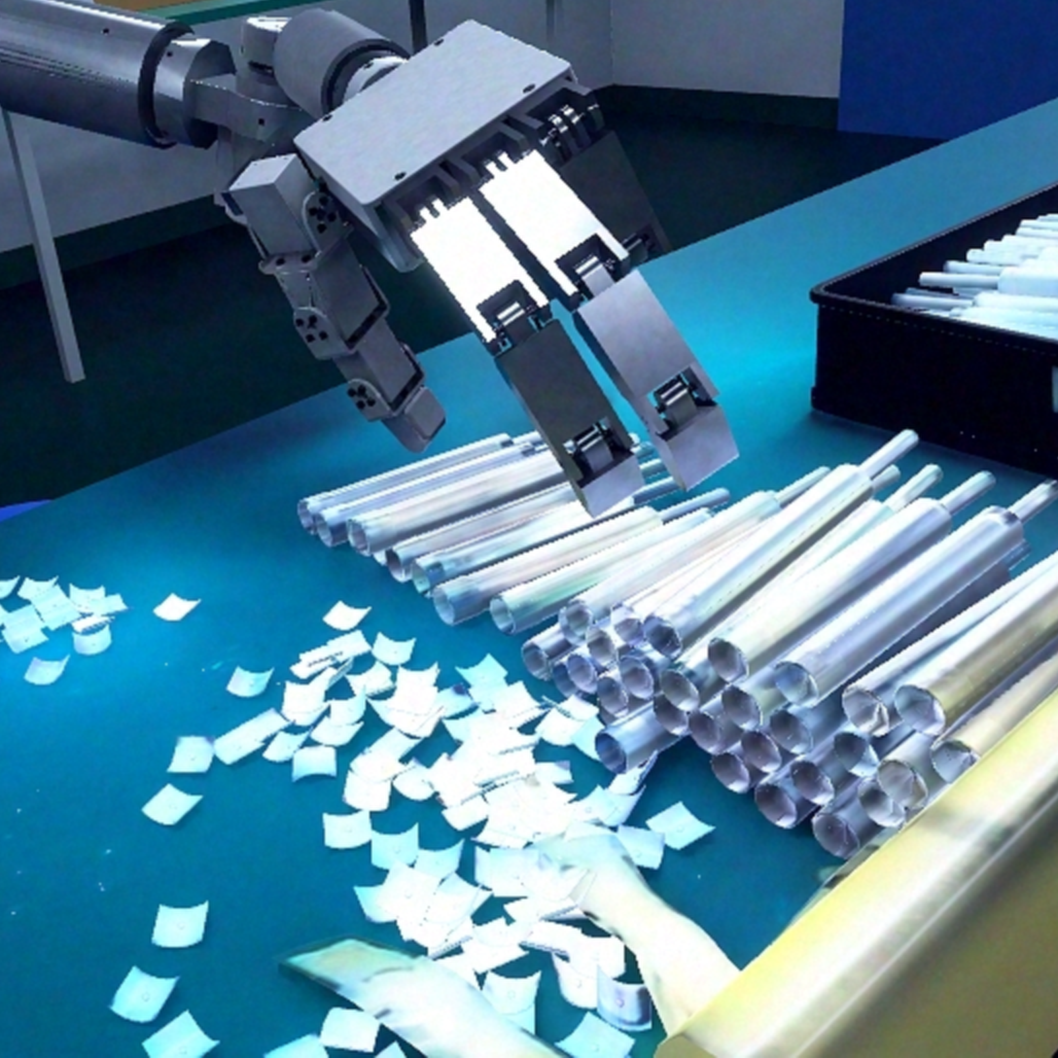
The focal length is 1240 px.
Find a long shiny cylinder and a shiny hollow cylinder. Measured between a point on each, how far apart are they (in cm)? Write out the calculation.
Long shiny cylinder: pixel (471, 498), depth ~ 53.6 cm
Shiny hollow cylinder: pixel (636, 732), depth ~ 39.7 cm
Gap across the image ~ 8.6 cm
Depth gap = 53.6 - 39.7 = 13.9 cm
Straight-line distance = sqrt(gap across the image**2 + depth gap**2) = sqrt(8.6**2 + 13.9**2) = 16.3 cm
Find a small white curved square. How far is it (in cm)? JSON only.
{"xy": [351, 1027], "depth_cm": 31.9}
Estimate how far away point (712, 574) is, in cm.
39.6
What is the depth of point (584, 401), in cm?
42.9
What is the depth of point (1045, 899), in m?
0.255
